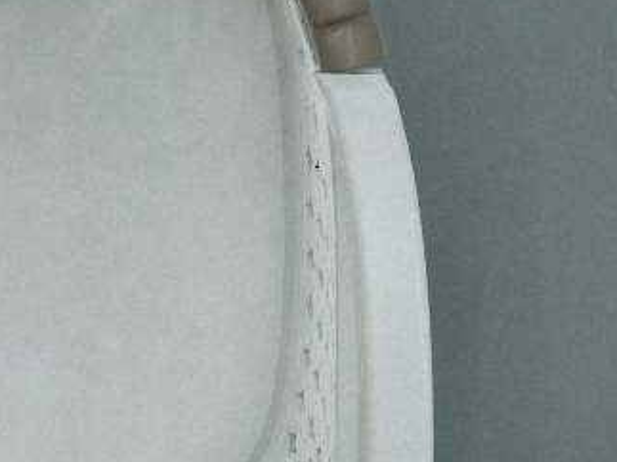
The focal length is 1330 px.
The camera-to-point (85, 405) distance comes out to 34.8 cm.
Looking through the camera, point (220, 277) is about 33.9 cm away.
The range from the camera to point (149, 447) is 35.2 cm.
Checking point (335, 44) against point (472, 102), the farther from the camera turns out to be point (472, 102).
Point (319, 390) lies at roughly 30.9 cm from the camera.
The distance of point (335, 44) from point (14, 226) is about 18.0 cm.
